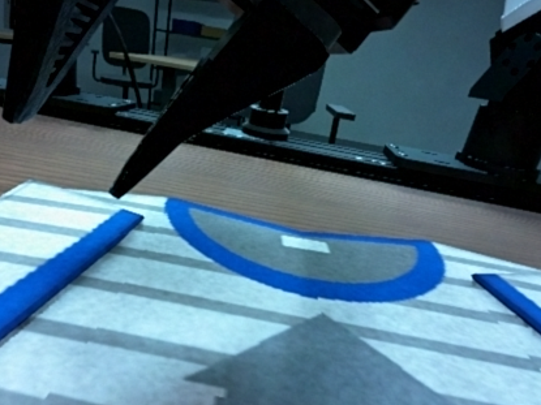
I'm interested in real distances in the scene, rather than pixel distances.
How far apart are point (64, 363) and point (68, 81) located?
38.1 cm

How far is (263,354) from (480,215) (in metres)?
0.281

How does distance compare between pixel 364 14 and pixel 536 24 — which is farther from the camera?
pixel 536 24

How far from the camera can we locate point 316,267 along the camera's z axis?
0.186m

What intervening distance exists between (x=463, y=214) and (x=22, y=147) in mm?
375

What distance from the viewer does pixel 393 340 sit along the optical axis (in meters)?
0.148

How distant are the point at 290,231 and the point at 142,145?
13.2cm

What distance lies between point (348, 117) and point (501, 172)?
3.544ft

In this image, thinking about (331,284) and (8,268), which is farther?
(331,284)

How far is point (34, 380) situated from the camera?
9.4cm

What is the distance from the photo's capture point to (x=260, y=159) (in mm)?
375

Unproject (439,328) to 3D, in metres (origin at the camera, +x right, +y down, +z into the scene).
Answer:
(0.068, 0.051, 0.162)

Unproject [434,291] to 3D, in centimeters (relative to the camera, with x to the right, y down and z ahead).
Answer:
(7.8, 4.2, 19.0)

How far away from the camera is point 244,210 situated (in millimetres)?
245

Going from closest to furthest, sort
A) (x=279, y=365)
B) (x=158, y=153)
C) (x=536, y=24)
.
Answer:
(x=158, y=153) → (x=279, y=365) → (x=536, y=24)

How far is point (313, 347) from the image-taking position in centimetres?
13.4

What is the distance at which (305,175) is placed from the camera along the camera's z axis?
35.2 centimetres

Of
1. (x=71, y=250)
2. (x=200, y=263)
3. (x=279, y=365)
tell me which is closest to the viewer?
(x=279, y=365)

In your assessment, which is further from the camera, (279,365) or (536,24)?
(536,24)

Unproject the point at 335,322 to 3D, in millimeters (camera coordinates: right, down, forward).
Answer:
(25, 47, 150)

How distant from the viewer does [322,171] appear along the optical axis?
1.237 feet

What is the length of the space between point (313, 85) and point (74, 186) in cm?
159.7

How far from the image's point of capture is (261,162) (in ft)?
1.201
